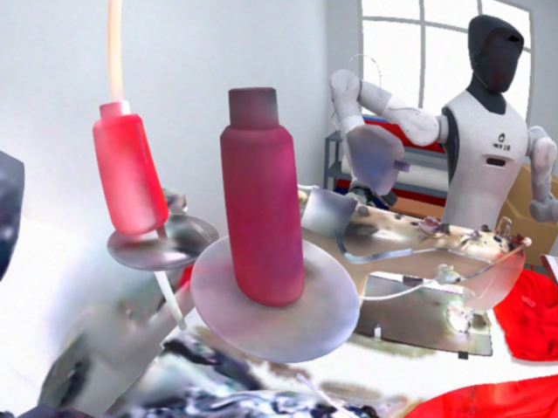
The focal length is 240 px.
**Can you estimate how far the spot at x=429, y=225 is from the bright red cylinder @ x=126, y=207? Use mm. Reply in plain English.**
The segment joining the bright red cylinder @ x=126, y=207 and the spot at x=429, y=225 has a length of 417 millimetres.

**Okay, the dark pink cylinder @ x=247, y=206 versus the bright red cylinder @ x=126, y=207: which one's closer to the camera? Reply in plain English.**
The nearer to the camera, of the dark pink cylinder @ x=247, y=206 and the bright red cylinder @ x=126, y=207, is the dark pink cylinder.

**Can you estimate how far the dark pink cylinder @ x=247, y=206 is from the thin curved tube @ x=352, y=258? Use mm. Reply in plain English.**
The distance from the thin curved tube @ x=352, y=258 to the dark pink cylinder @ x=247, y=206 is 286 millimetres.

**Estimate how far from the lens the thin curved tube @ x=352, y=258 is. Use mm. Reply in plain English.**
The range from the camera to the thin curved tube @ x=352, y=258 is 353 millimetres.

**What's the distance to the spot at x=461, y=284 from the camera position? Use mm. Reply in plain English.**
The camera sees the spot at x=461, y=284 at a depth of 325 millimetres.

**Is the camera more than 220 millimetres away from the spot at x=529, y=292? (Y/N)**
Y.

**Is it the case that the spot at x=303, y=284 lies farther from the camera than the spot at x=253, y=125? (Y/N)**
Y.

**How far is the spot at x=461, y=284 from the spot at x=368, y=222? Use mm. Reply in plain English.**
The straight-line distance between the spot at x=461, y=284 and the spot at x=368, y=222 is 207 millimetres.

